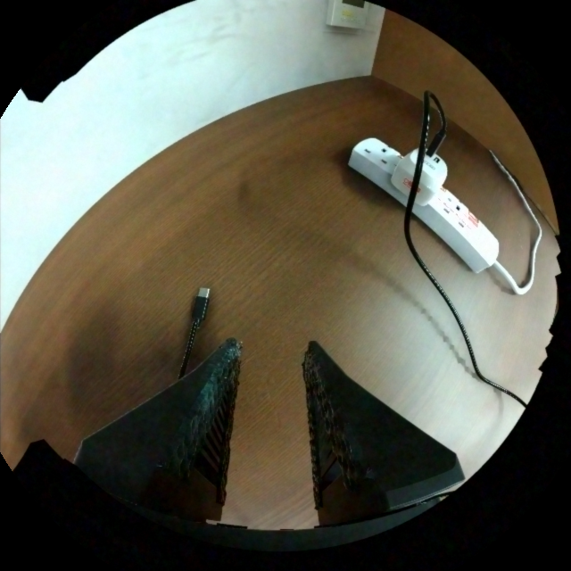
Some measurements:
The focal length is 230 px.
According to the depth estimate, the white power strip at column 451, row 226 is 18.4 centimeters from the camera.
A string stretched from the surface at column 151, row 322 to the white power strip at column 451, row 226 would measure 29.6 centimeters.
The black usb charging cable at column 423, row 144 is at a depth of 9.2 centimeters.
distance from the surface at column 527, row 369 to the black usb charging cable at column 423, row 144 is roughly 29.9 centimeters
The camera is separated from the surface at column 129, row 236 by 19.2 centimeters.
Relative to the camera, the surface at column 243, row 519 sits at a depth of 11.0 centimeters.
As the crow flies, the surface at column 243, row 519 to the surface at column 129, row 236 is 28.1 centimeters.
